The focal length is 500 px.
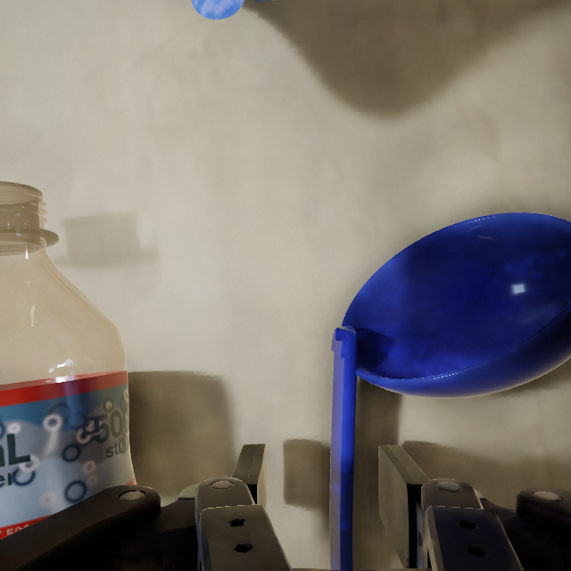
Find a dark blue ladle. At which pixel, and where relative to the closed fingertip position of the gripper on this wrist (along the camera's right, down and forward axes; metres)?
[429, 326], offset (0.036, -0.047, 0.008)

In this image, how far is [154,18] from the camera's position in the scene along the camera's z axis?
0.18 metres

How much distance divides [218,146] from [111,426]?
0.10m

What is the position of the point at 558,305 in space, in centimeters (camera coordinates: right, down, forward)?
(8.0, 0.6, 14.8)

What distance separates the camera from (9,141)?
18.4 cm

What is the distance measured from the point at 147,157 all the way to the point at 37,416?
96 mm

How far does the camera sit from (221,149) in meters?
0.18

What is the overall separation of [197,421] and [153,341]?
3.1 cm

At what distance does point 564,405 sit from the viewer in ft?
0.53

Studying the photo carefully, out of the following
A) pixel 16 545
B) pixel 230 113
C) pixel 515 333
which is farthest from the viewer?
pixel 230 113

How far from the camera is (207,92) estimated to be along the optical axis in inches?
6.98

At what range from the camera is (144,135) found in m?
0.18

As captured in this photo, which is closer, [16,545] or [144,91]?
[16,545]

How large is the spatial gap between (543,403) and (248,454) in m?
0.10

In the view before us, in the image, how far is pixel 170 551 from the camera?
100 mm

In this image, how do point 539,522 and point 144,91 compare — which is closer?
point 539,522

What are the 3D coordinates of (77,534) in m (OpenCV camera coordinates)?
(-0.036, 0.043, 0.087)

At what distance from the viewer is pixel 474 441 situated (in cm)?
16.2
